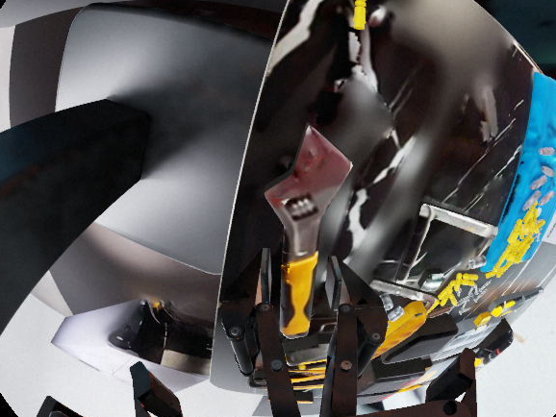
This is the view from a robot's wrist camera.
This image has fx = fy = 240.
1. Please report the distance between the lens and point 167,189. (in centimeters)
roughly 48.0 centimeters
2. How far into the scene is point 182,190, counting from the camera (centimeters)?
roughly 48.0 centimeters
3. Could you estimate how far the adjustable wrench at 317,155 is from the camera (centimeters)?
roughly 10.3 centimeters
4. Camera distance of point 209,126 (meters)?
roughly 0.411 meters
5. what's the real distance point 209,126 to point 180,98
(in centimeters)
roughly 8.0 centimeters
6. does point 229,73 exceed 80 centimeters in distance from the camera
nope
